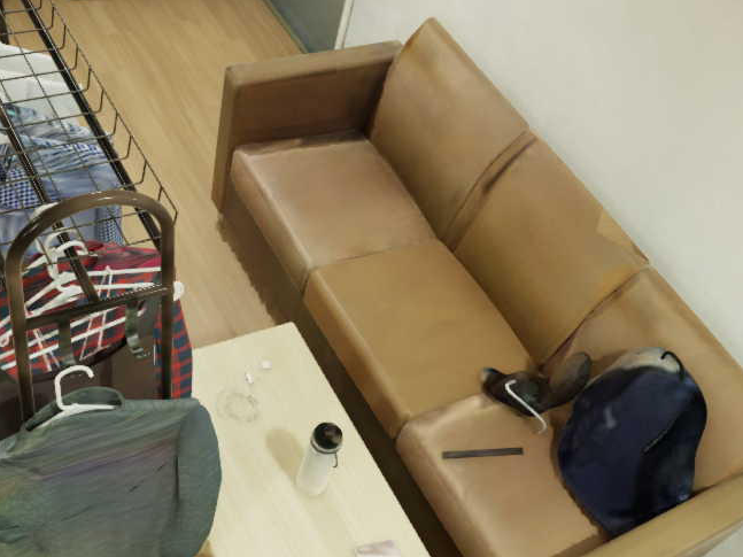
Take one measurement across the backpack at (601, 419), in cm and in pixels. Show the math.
Physical size ≈ 41.8 cm
Endpoints: (557, 457), (677, 357)
Size in the image = √((677 - 557)² + (457 - 357)²) = 156 px
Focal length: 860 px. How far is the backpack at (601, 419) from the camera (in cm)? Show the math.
Distance = focal length × physical size / size in the image = 860 × 41.8 / 156 = 230.4 cm
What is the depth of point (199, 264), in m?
3.18
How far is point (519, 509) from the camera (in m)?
2.31
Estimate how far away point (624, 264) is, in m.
2.43
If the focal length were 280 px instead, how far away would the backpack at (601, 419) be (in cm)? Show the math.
Distance = focal length × physical size / size in the image = 280 × 41.8 / 156 = 75.0 cm
